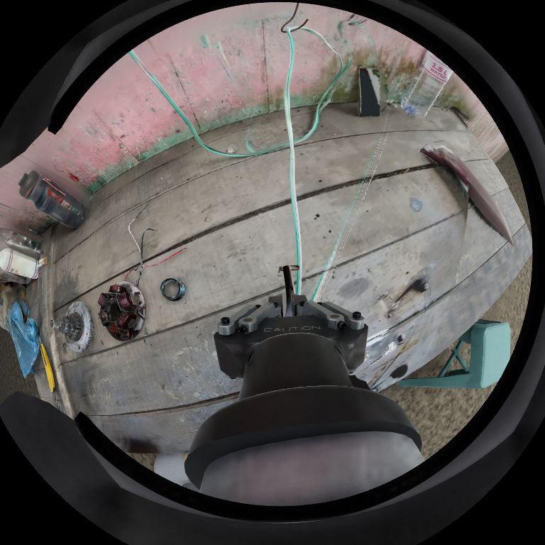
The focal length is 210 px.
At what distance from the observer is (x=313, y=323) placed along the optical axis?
0.419 ft

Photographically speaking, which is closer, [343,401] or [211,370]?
[343,401]

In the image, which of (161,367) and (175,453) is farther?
(175,453)

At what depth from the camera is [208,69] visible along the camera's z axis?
0.276 meters

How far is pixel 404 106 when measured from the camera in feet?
1.534

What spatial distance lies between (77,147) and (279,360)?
1.916 ft

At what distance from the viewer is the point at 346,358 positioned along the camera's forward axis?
101mm

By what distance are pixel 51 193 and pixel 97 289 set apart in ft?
0.870

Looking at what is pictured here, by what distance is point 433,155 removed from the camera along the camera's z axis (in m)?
0.400

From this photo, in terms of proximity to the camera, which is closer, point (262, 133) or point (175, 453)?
point (262, 133)

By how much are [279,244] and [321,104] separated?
450 mm

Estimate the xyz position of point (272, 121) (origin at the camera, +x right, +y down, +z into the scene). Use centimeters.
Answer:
(0.1, -37.9, 44.1)

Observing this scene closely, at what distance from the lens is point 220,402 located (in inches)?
11.76

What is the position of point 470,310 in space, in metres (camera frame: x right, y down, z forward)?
(0.425, 0.082, 0.311)

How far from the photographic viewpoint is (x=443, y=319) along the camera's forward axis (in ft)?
1.026

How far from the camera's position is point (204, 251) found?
367mm

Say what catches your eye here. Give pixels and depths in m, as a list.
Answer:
- maroon pointed slab [482,200]: 0.336 m
- turquoise plastic stool [485,364]: 0.402 m
- wooden board [45,310]: 0.331 m
- phone [369,107]: 0.422 m
- dark motor stator [121,314]: 0.302 m
- bent metal rod [288,287]: 0.233 m

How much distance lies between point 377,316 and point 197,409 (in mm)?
345
